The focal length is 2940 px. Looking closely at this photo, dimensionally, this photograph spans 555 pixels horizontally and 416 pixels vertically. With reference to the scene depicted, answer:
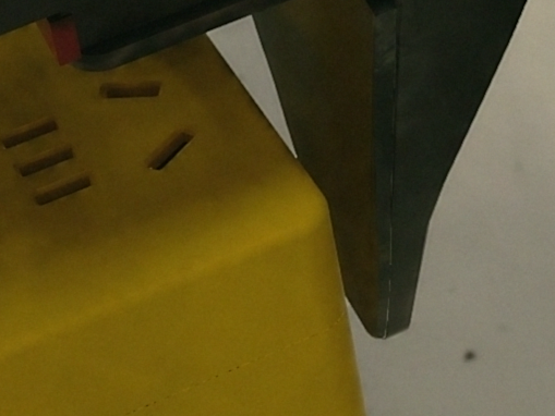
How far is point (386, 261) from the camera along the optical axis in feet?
1.25

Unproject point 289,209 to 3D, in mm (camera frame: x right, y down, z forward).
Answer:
(1, 0, 357)

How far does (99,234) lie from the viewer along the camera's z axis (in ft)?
1.18

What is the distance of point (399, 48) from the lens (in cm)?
34.8

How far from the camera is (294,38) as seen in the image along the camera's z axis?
37.9 cm

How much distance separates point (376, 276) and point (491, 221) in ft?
0.33

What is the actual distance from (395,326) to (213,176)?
44 millimetres

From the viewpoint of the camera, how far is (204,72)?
0.38m

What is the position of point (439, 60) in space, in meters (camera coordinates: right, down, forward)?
(0.020, -0.018, 0.353)

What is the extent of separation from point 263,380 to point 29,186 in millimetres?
38

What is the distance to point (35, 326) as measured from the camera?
349mm

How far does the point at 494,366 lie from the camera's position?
0.46 meters

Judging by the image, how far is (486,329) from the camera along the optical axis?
0.46 metres

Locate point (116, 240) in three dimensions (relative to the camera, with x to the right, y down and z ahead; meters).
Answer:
(-0.020, 0.004, 0.358)

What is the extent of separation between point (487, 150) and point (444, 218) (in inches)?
0.69

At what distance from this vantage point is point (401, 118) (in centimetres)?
35.9
